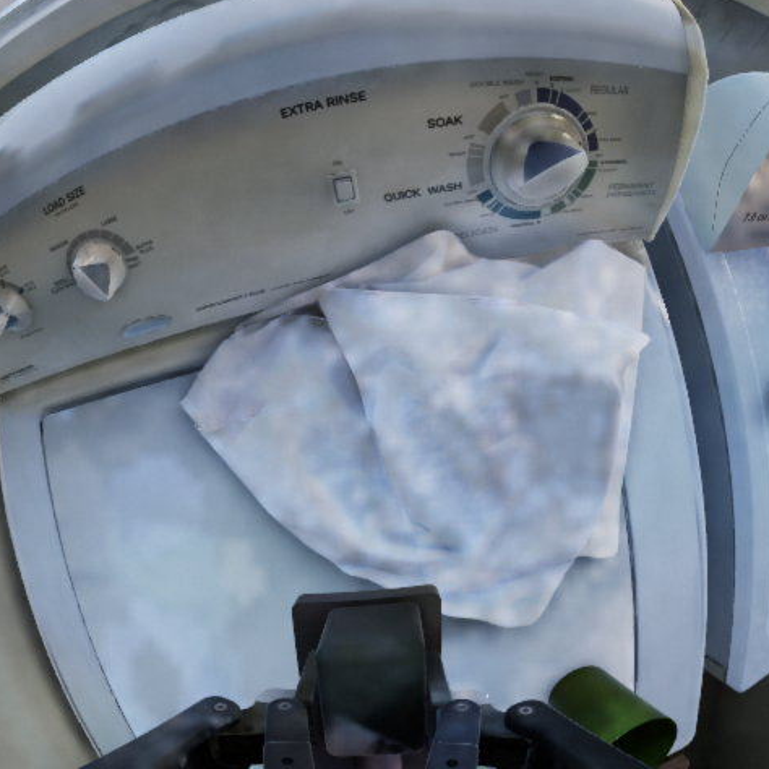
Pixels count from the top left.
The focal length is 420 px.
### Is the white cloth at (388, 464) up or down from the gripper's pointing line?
up

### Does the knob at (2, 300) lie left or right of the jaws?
left

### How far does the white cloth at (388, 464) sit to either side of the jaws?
right by 0.007 m

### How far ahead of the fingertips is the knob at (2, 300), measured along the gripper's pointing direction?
0.044 m

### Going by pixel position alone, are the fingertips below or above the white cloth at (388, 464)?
below

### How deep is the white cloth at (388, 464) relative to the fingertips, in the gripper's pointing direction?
0.100 m

